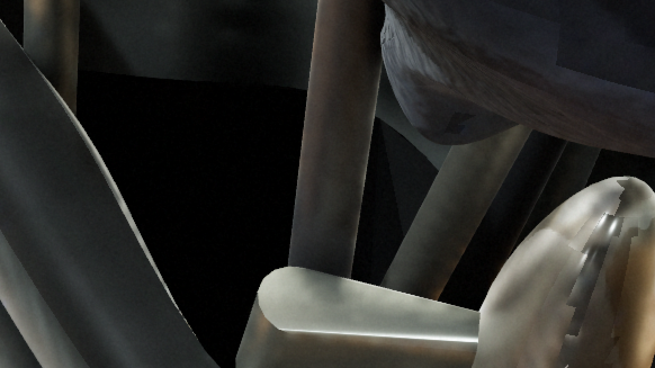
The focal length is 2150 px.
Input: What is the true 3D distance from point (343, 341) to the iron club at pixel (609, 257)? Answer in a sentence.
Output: My estimate is 43 mm.
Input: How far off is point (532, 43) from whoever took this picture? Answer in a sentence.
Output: It's about 196 mm away.
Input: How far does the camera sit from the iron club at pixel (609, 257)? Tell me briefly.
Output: Close to 272 mm.
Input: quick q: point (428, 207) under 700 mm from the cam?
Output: yes
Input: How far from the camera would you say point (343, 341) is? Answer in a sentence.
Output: It's 297 mm away.
